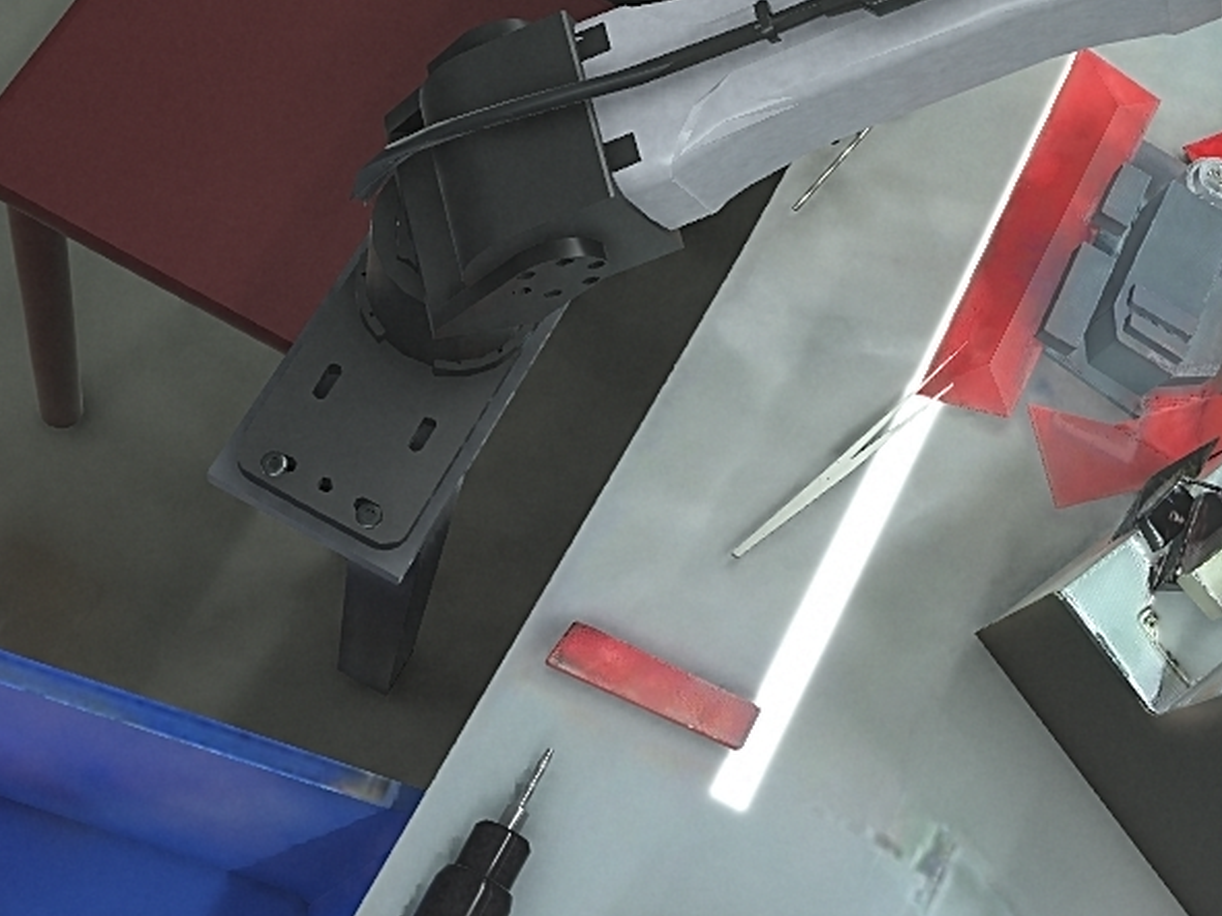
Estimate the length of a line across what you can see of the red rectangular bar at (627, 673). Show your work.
Physical size ≈ 8.1 cm
Edge pixels: (558, 641), (751, 731)
Apparent size = √((751 - 558)² + (731 - 641)²) = 213 px
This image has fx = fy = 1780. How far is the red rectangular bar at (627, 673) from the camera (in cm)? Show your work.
Depth = focal length × physical size / apparent size = 1780 × 8.1 / 213 = 67.7 cm
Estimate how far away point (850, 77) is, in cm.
54.7
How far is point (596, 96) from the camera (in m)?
0.557
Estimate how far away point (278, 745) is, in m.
0.682
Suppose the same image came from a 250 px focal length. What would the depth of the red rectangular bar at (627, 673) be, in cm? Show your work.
Depth = focal length × physical size / apparent size = 250 × 8.1 / 213 = 9.5 cm
